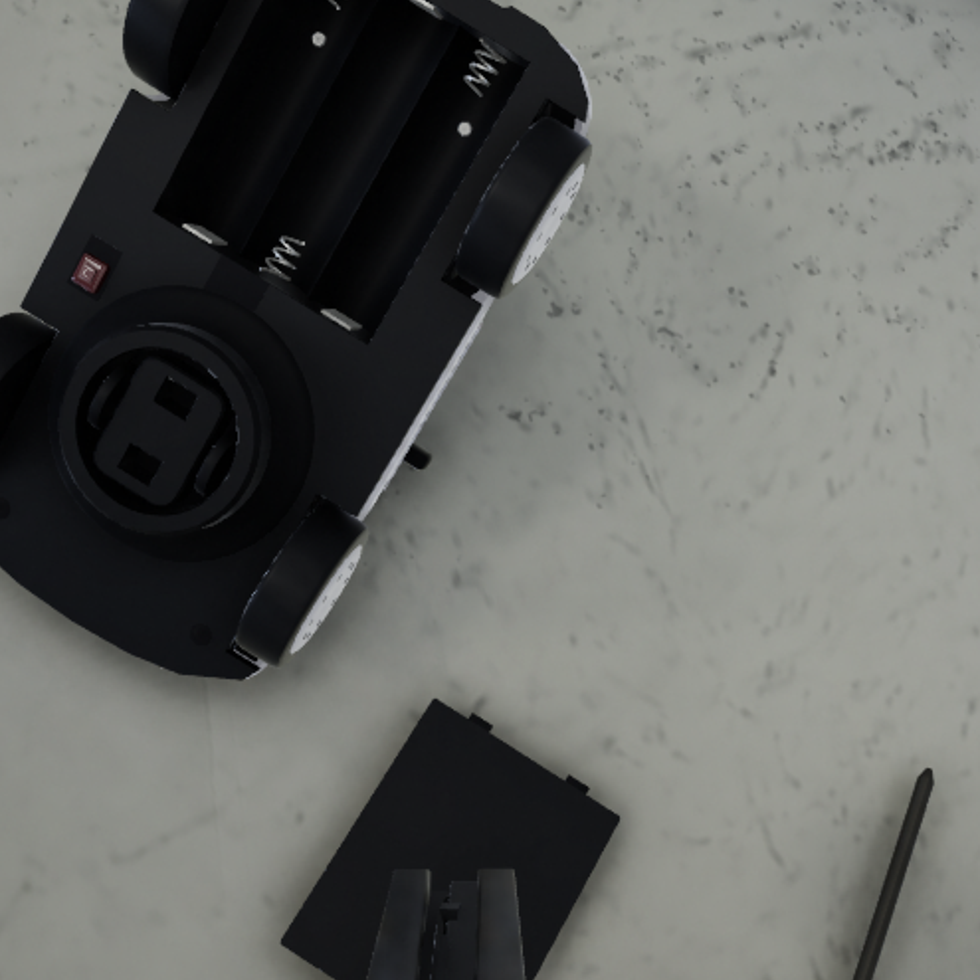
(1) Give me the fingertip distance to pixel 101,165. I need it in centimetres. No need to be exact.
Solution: 15 centimetres
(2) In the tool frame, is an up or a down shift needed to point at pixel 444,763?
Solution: down
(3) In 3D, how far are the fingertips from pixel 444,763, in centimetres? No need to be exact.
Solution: 11 centimetres
